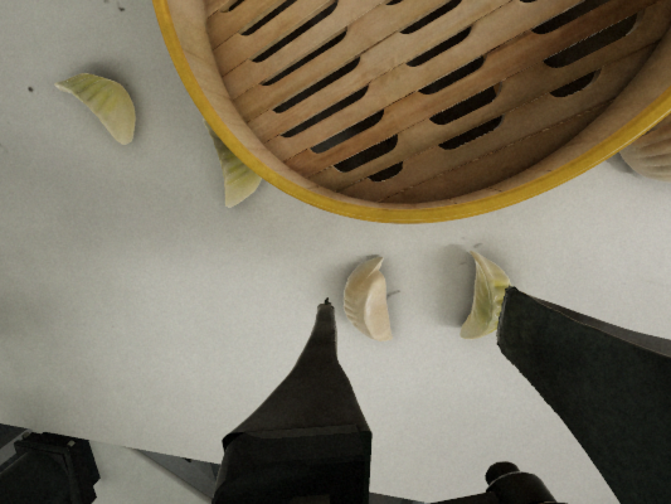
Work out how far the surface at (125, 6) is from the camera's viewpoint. 19.2 cm
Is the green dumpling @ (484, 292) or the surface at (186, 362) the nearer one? the green dumpling @ (484, 292)
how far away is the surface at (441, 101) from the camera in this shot 15.4 cm
